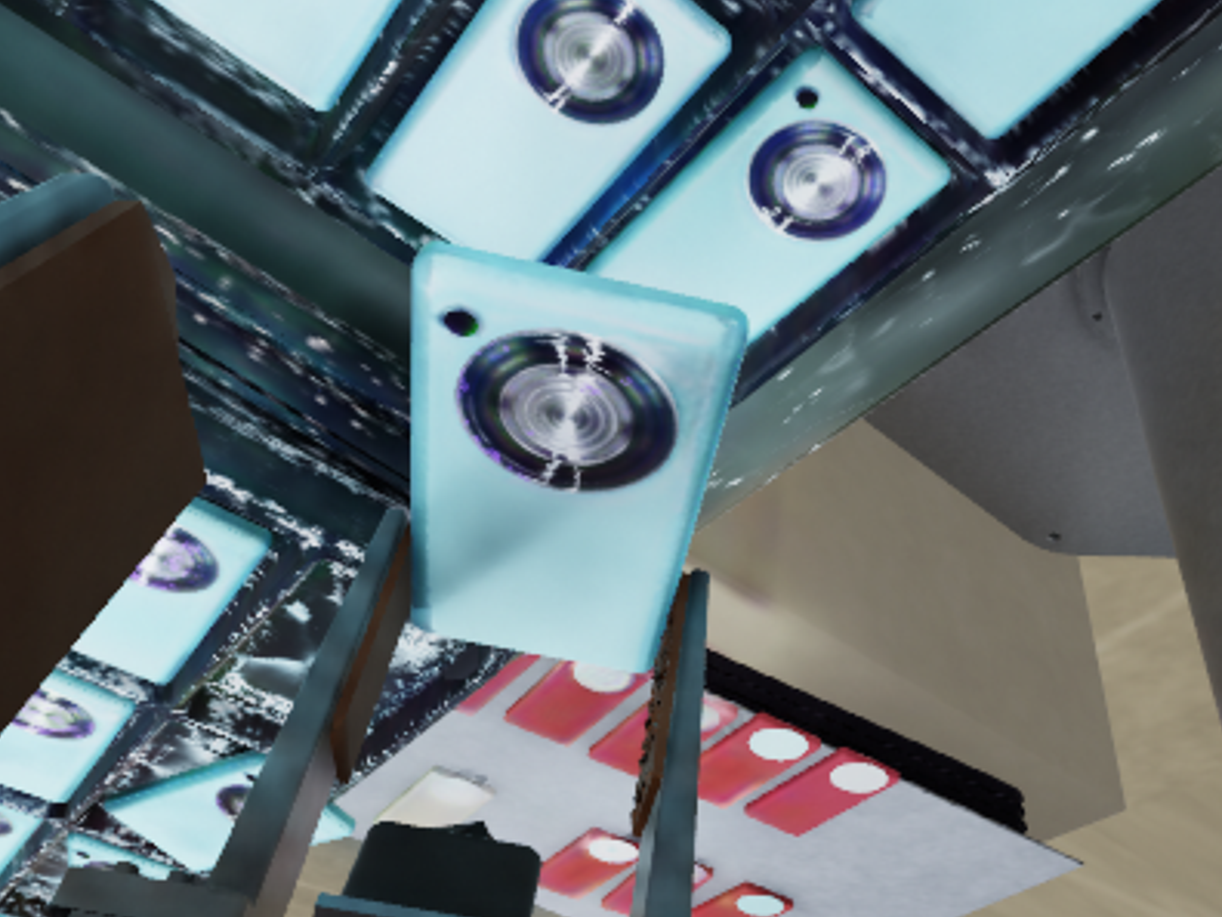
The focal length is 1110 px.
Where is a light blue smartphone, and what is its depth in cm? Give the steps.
Position in the image: (550, 41)
Edges: (460, 34), (625, 167)
Size in the image = √((625 - 460)² + (167 - 34)²) = 212 px
Physical size ≈ 5.5 cm
Depth = focal length · physical size / size in the image = 1110 · 5.5 / 212 = 28.8 cm
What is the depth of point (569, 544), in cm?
22.0
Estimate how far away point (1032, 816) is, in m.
0.984
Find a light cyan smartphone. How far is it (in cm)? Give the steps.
Position in the image: (538, 470)
Edges: (410, 432), (703, 494)
Size in the image = √((703 - 410)² + (494 - 432)²) = 299 px
Physical size ≈ 5.5 cm
Depth = focal length · physical size / size in the image = 1110 · 5.5 / 299 = 20.4 cm
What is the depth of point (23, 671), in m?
0.069
